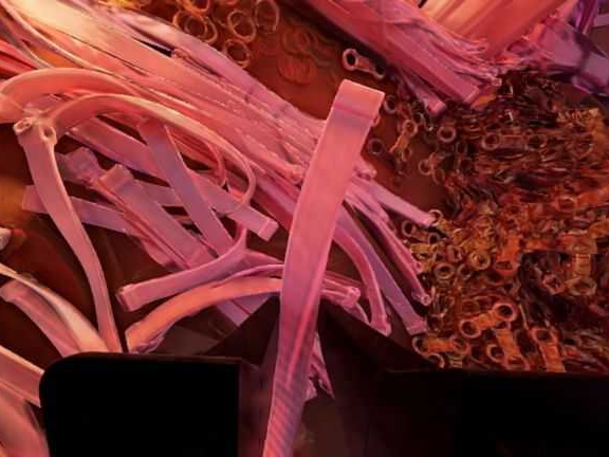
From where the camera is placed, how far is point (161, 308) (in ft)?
0.518

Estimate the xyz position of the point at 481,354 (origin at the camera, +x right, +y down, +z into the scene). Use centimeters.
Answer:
(19.2, 14.2, 29.7)

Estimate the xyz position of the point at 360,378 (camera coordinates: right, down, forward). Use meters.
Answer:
(0.013, 0.040, 0.065)

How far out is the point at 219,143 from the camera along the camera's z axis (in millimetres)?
157

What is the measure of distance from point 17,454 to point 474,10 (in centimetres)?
51.0

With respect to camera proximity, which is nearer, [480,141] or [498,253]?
[498,253]

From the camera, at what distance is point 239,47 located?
0.733 ft

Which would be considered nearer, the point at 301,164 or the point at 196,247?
the point at 196,247

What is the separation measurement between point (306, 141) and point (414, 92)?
0.154 metres

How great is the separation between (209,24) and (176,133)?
123mm

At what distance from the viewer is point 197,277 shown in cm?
17.3

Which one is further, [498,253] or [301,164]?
[498,253]

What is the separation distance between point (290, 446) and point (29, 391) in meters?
0.165

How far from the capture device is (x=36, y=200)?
0.472 feet

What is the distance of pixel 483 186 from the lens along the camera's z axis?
0.333 m

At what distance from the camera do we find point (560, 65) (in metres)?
0.355

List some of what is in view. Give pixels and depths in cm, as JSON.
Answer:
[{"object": "pink strap", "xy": [312, 235], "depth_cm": 9.6}]

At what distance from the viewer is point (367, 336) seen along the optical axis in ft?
0.235
